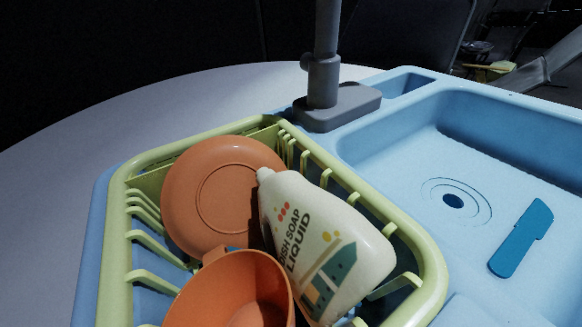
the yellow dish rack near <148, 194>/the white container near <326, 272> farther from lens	yellow dish rack
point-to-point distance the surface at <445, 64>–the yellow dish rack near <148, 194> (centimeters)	99
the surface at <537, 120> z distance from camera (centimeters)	19
